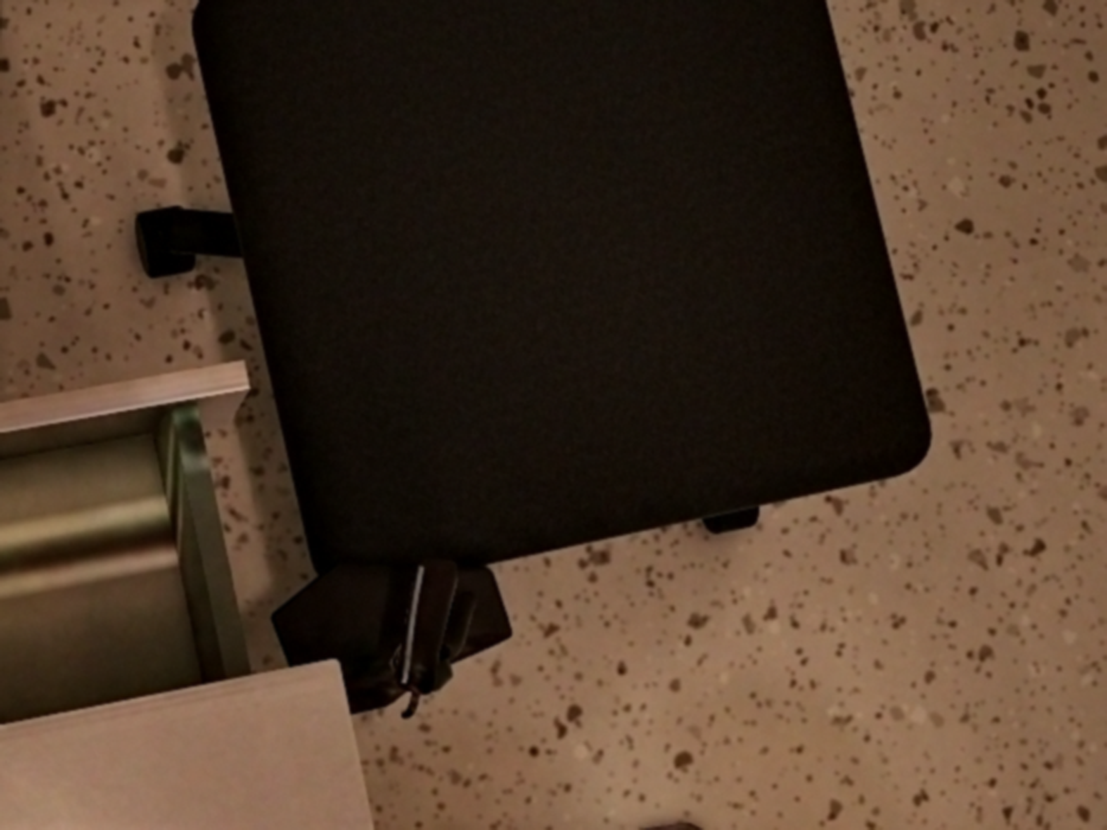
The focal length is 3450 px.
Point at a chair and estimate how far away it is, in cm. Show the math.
Position in the image: (476, 237)
Edges: (268, 368), (880, 217)
Size in pixels = sqrt((880 - 268)**2 + (368 - 217)**2) = 630 px
Physical size ~ 45.6 cm
Distance = focal length * physical size / size in pixels = 3450 * 45.6 / 630 = 249.7 cm
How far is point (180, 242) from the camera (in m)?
2.76
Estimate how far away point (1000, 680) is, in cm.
295.2
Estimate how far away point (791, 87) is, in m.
2.48
